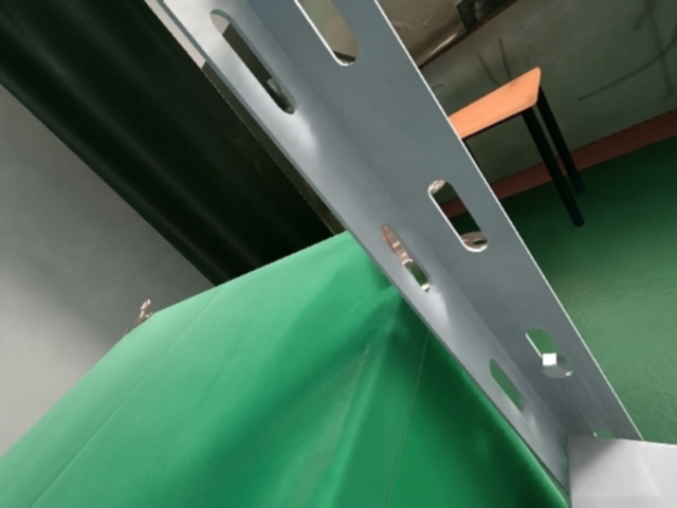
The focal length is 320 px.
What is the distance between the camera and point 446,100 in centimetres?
132.8

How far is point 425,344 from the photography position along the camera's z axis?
0.424ft

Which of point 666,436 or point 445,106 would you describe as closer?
point 666,436

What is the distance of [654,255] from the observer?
83.9 centimetres

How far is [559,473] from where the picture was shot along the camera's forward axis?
148 mm

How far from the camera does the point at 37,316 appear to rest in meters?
1.46

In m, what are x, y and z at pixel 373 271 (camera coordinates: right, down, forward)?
(0.017, 0.008, 0.155)

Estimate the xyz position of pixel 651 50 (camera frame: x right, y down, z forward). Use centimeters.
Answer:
(97.6, -63.6, 100.8)

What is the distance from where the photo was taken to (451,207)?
1.63m

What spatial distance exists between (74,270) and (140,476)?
6.181 feet

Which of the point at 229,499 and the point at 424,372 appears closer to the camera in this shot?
the point at 229,499

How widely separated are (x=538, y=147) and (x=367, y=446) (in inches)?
44.32

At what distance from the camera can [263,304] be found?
0.22 meters

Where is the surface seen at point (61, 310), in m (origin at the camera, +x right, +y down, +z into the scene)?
(-1.302, 0.266, 1.520)

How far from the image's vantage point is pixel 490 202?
0.10 metres

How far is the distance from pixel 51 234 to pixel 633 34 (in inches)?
96.32

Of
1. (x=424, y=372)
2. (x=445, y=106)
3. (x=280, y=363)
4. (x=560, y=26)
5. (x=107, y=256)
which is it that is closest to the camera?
(x=424, y=372)

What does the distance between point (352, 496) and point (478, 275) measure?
0.279ft

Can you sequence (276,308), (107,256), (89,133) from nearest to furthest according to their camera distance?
(276,308), (89,133), (107,256)

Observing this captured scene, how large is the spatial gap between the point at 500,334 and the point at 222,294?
258mm

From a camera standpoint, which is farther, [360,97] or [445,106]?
[445,106]

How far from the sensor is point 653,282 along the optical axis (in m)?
0.79

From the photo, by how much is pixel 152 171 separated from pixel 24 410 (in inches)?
44.83
